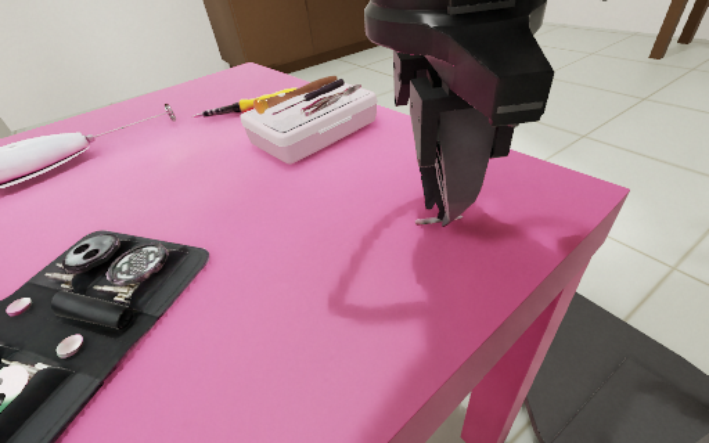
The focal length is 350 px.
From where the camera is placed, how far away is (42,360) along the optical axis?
0.573 feet

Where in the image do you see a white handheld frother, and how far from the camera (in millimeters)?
(33, 151), 322 millimeters

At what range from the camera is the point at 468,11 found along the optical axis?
0.387 feet

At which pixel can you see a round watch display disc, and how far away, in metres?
(139, 270), 0.206 metres

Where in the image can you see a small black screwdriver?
(324, 90)

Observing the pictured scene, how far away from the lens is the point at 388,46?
0.452 feet

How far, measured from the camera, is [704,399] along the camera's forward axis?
49.2cm

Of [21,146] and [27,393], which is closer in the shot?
[27,393]

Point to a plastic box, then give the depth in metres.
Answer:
[259, 133], 0.307 metres

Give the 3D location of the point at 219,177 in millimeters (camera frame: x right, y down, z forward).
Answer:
(-116, -37, 301)

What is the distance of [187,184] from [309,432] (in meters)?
0.231

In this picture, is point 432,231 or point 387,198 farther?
point 387,198

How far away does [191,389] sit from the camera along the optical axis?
15.9cm

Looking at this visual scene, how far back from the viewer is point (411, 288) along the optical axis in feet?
0.621

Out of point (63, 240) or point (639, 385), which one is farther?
point (639, 385)

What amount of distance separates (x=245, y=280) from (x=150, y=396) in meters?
0.071

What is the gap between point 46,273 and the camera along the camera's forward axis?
0.218 metres

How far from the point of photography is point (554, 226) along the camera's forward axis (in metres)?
0.214

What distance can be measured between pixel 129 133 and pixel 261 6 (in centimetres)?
166.8

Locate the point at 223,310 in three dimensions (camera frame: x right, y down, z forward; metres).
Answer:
(-0.071, 0.049, 0.191)

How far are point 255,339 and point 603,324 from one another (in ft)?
2.096
